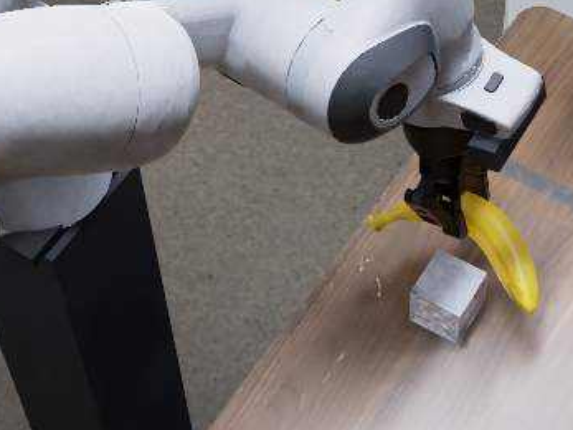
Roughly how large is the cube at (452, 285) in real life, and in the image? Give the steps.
Real span ≈ 7.3 cm
Endpoints: (430, 330), (465, 261)
Span in pixels = √((465 - 430)² + (330 - 261)²) = 77 px
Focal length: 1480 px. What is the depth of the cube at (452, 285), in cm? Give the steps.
Distance = focal length × real span / span in pixels = 1480 × 7.3 / 77 = 140.3 cm
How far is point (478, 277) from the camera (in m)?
1.36
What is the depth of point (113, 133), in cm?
91.5
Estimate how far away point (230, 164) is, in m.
2.59
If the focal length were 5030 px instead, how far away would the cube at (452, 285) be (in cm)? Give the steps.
Distance = focal length × real span / span in pixels = 5030 × 7.3 / 77 = 476.9 cm
